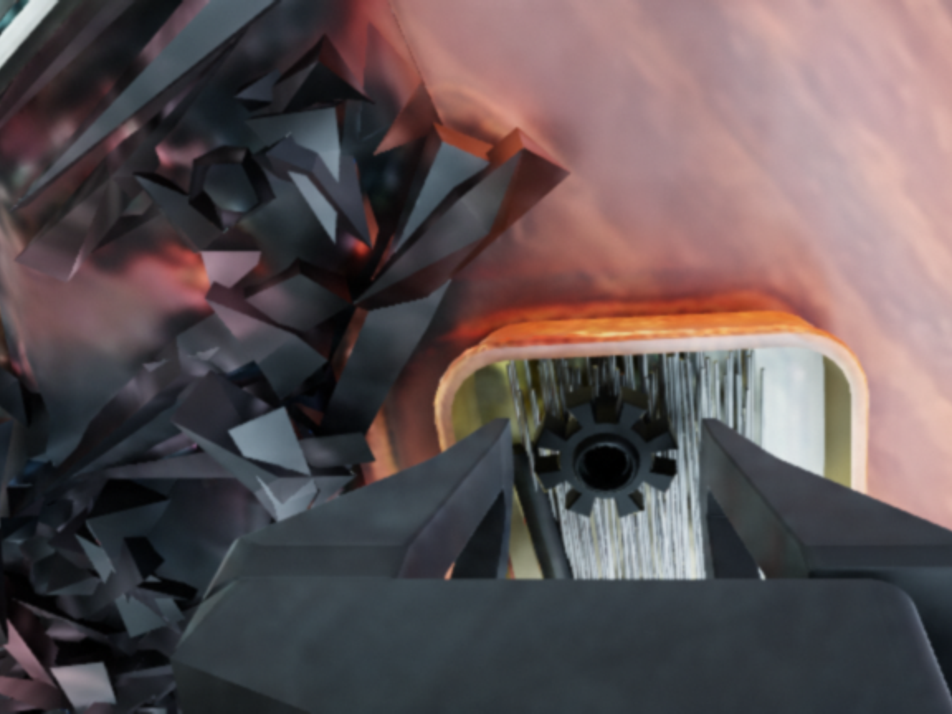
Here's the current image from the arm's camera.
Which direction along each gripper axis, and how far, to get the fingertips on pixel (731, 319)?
The gripper should go 2.2 cm to the right, 2.3 cm up and 0.6 cm forward.
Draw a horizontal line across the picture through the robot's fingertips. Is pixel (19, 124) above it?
Yes.
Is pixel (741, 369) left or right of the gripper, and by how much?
2.5 cm to the right, roughly.
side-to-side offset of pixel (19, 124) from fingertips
Something like 9.5 cm to the left.
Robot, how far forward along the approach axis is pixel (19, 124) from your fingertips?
0.8 cm in the pointing direction.
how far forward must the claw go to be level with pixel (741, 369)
1.0 cm.
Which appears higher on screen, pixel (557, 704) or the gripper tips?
In the photo, the gripper tips appear higher than pixel (557, 704).
